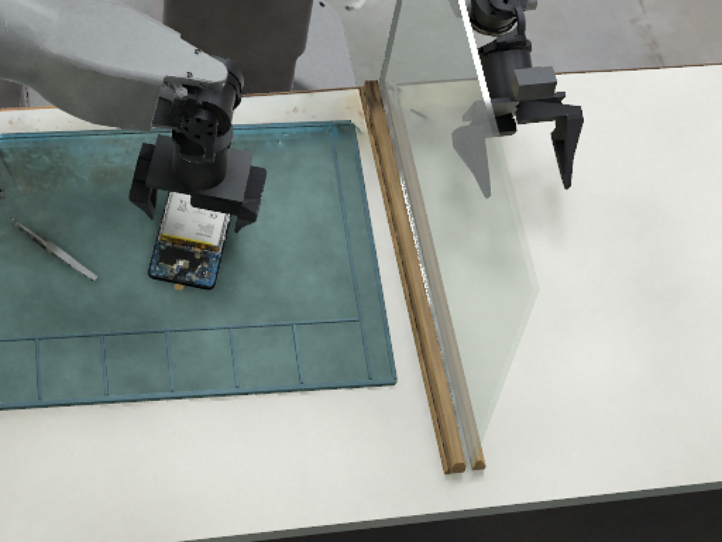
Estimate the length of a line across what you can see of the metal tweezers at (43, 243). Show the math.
Physical size ≈ 11.4 cm
Endpoints: (13, 223), (97, 278)
Apparent size = √((97 - 13)² + (278 - 223)²) = 100 px
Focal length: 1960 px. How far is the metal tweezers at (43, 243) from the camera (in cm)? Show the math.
Distance from the camera = focal length · physical size / apparent size = 1960 · 11.4 / 100 = 223.4 cm
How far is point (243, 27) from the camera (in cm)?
240.8
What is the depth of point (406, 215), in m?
2.157
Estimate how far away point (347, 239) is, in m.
2.148
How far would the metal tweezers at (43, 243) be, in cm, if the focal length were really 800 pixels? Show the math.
Distance from the camera = focal length · physical size / apparent size = 800 · 11.4 / 100 = 91.2 cm
